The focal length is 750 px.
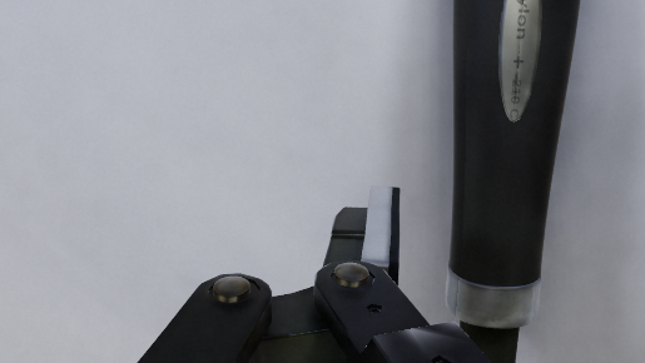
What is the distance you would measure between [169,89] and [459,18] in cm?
8.1

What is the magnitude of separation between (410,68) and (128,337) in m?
0.119

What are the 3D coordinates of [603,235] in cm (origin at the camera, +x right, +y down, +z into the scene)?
(7.8, 1.5, 20.9)

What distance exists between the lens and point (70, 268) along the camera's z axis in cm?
22.9

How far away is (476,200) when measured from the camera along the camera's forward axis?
179 millimetres

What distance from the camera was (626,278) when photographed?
0.213 m

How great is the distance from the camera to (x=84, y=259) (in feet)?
0.746

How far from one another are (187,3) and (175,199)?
56 mm

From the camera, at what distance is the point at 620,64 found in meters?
0.190

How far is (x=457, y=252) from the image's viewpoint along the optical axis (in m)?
0.187

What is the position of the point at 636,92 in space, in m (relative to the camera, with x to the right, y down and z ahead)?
(0.082, -0.023, 0.192)

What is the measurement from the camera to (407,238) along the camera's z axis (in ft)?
0.705

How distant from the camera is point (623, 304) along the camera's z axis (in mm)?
216

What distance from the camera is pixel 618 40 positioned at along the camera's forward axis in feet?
0.616

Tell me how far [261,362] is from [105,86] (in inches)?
4.54

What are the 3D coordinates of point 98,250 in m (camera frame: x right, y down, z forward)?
(-0.065, 0.020, 0.226)
